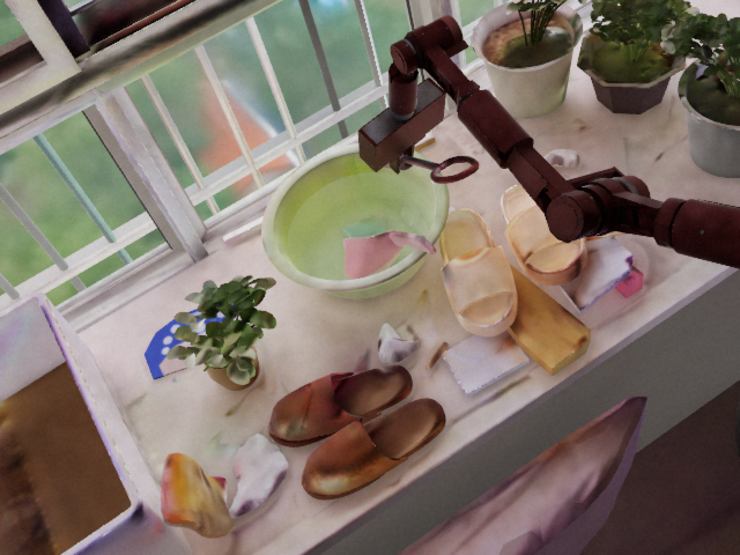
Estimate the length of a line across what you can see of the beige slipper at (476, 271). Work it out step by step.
Physical size ≈ 12.0 cm
Edge pixels: (444, 282), (508, 262)
Apparent size = √((508 - 444)² + (282 - 262)²) = 67 px
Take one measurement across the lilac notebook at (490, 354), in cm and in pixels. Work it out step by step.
Physical size ≈ 12.4 cm
Edge pixels: (454, 375), (514, 341)
Apparent size = √((514 - 454)² + (375 - 341)²) = 69 px
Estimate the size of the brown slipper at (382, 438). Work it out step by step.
Physical size ≈ 26.6 cm
Edge pixels: (305, 490), (437, 402)
Apparent size = √((437 - 305)² + (490 - 402)²) = 159 px
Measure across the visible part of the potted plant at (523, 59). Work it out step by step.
Physical size ≈ 20.3 cm
Edge pixels: (489, 76), (582, 32)
Apparent size = √((582 - 489)² + (76 - 32)²) = 103 px
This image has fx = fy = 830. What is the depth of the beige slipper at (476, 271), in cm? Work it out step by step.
Depth = focal length · physical size / apparent size = 830 · 12.0 / 67 = 148.7 cm
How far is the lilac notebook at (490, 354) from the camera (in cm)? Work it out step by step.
Depth = focal length · physical size / apparent size = 830 · 12.4 / 69 = 149.2 cm
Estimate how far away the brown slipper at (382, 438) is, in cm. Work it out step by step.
Depth = focal length · physical size / apparent size = 830 · 26.6 / 159 = 138.9 cm
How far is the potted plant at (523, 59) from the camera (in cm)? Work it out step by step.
Depth = focal length · physical size / apparent size = 830 · 20.3 / 103 = 163.6 cm
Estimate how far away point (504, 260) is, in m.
1.466
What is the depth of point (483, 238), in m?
1.549
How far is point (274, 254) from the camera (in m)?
1.563
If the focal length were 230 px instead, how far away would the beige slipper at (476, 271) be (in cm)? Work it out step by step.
Depth = focal length · physical size / apparent size = 230 · 12.0 / 67 = 41.2 cm
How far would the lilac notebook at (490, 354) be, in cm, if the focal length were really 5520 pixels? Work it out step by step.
Depth = focal length · physical size / apparent size = 5520 · 12.4 / 69 = 992.0 cm
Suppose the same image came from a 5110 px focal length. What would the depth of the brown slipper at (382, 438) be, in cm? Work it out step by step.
Depth = focal length · physical size / apparent size = 5110 · 26.6 / 159 = 854.9 cm
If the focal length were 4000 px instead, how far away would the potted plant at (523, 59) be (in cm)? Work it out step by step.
Depth = focal length · physical size / apparent size = 4000 · 20.3 / 103 = 788.3 cm
